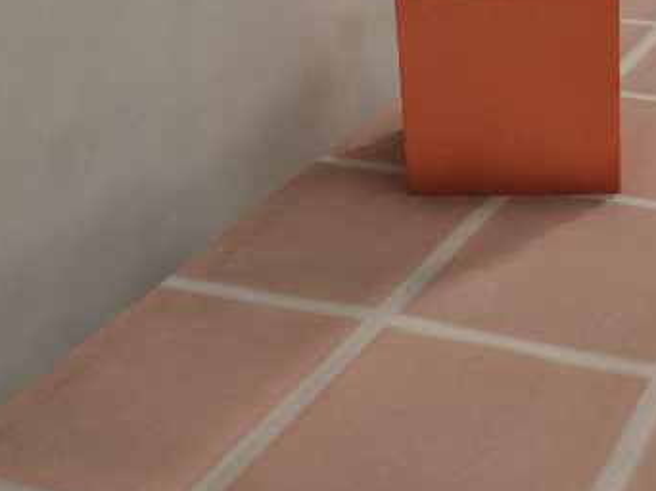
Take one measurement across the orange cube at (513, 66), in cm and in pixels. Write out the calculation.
Physical size ≈ 3.4 cm
Edge pixels: (399, 68), (619, 65)
Size in the image = √((619 − 399)² + (68 − 65)²) = 220 px
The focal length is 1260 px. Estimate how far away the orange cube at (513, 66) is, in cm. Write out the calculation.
Distance from the camera = focal length × physical size / size in the image = 1260 × 3.4 / 220 = 19.5 cm
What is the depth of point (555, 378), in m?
0.152
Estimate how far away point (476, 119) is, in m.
0.199
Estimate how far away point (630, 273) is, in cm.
17.6
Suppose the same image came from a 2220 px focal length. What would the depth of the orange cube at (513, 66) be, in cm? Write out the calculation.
Distance from the camera = focal length × physical size / size in the image = 2220 × 3.4 / 220 = 34.3 cm
